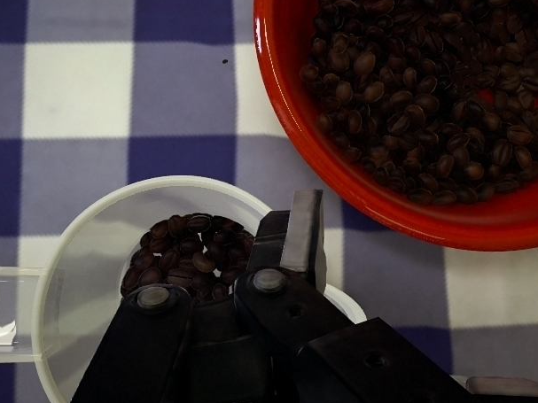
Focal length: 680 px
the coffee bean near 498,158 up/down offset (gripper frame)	down 3 centimeters
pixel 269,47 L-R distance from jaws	left 6 centimeters
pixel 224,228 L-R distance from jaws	left 8 centimeters
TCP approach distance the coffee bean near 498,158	10 centimeters
